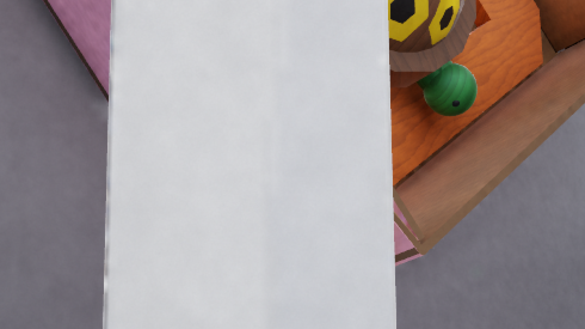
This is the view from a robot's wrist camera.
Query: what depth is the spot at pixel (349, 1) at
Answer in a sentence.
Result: The spot at pixel (349, 1) appears at a camera distance of 14.6 centimeters.
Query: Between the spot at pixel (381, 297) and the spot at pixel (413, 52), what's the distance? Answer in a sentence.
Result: The distance of the spot at pixel (381, 297) from the spot at pixel (413, 52) is about 23.4 centimeters.
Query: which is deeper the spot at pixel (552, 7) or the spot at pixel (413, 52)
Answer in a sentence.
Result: Seen from the camera, of the spot at pixel (552, 7) and the spot at pixel (413, 52) the further one is the spot at pixel (552, 7).
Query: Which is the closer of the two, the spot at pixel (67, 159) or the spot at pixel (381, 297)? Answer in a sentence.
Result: Checking the spot at pixel (67, 159) against the spot at pixel (381, 297), the one with less depth is the spot at pixel (381, 297).
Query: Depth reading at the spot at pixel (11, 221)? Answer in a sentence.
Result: The distance between the lens and the spot at pixel (11, 221) is 28.5 centimeters.
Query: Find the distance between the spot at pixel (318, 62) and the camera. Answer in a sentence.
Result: Seen from the camera, the spot at pixel (318, 62) lies at a depth of 14.4 centimeters.
